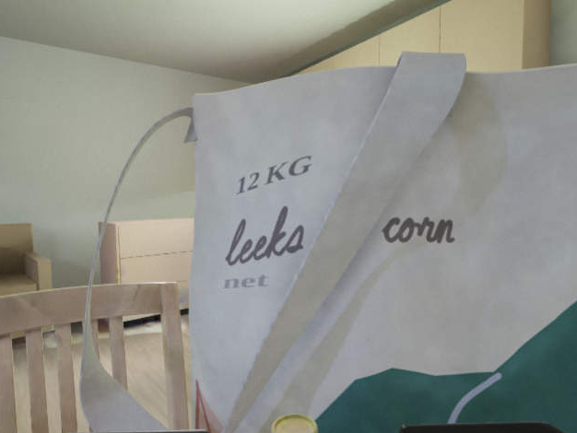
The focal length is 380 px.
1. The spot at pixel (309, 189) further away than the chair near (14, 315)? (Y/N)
N.
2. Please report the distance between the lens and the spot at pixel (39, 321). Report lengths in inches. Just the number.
26.9
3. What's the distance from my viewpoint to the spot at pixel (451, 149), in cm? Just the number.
20.6
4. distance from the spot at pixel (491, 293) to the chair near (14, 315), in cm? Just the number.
76.0
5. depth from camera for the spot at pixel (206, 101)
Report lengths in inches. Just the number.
9.6
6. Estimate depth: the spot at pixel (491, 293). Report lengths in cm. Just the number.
22.4
